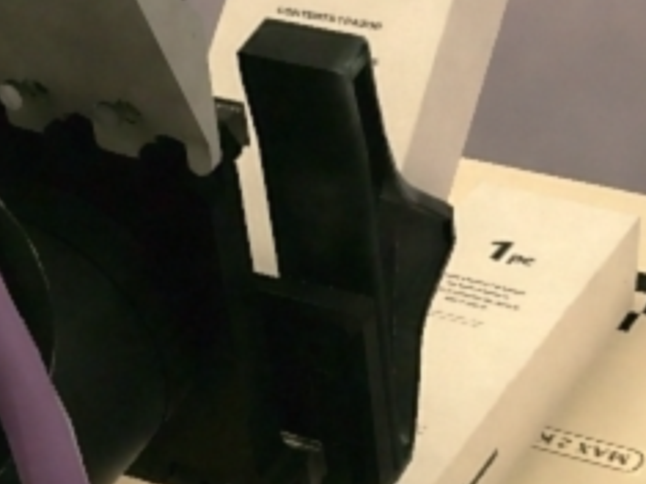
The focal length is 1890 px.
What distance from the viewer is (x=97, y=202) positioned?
338 mm

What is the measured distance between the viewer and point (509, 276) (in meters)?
0.571

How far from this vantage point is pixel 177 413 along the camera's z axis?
14.31 inches

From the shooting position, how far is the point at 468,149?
844 mm

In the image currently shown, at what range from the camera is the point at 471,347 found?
537 mm

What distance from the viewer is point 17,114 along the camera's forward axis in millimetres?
338

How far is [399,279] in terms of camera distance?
41.8cm

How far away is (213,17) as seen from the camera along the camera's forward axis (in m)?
0.884
